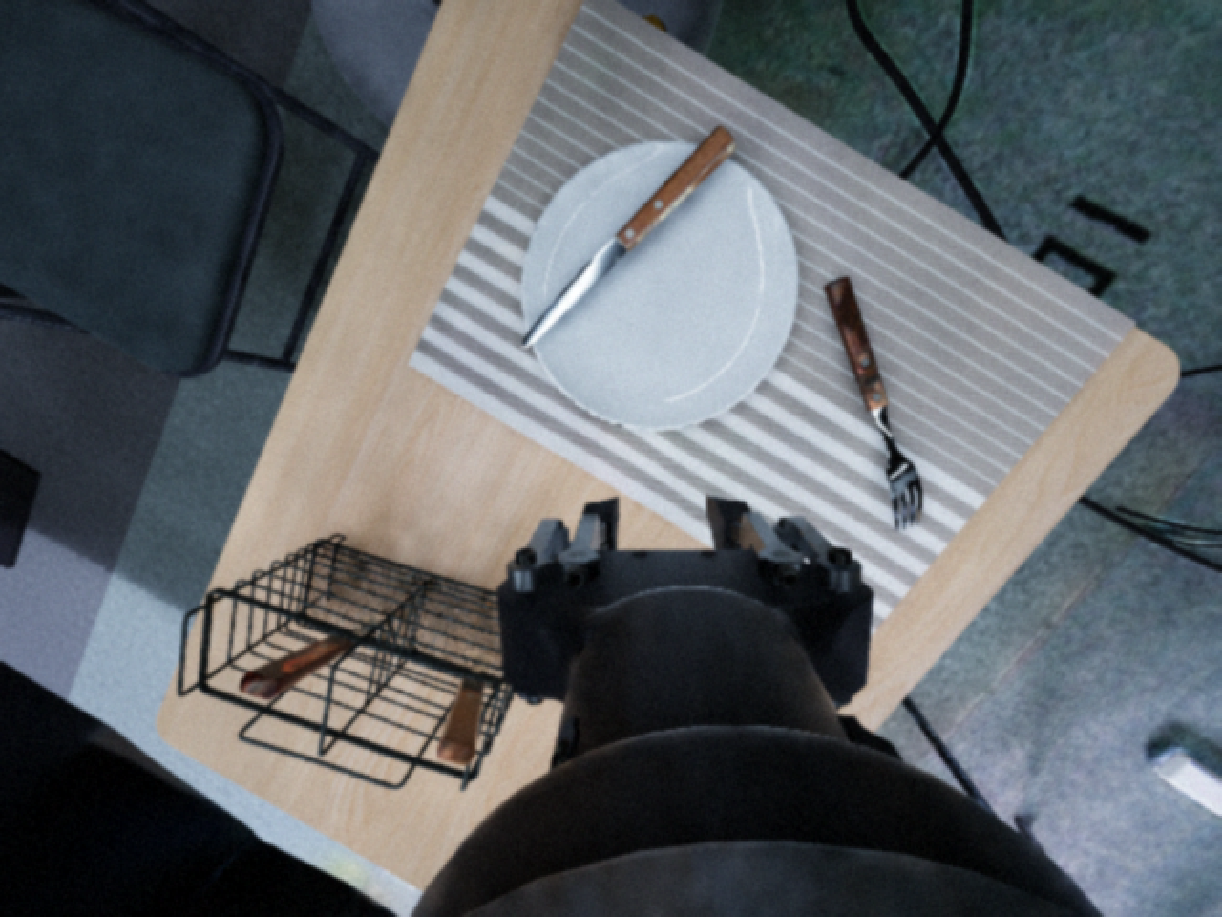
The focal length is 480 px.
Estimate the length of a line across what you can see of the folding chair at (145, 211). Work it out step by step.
Physical size ≈ 40.8 cm
Opposite edges: (102, 339), (204, 38)
Size in pixels = √((204 - 102)² + (339 - 38)²) = 318 px
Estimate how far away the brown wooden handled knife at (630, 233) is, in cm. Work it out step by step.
Physical size ≈ 20.1 cm
Opposite edges: (521, 343), (731, 133)
Size in pixels = √((731 - 521)² + (343 - 133)²) = 297 px
Depth = focal length · physical size / size in pixels = 480 · 20.1 / 297 = 32.5 cm
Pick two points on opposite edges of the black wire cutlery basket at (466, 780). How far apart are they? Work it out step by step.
Physical size ≈ 22.8 cm
Opposite edges: (198, 606), (507, 709)
Size in pixels = √((507 - 198)² + (709 - 606)²) = 326 px
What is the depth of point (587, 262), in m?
0.36
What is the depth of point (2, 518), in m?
1.22
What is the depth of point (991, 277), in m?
0.34
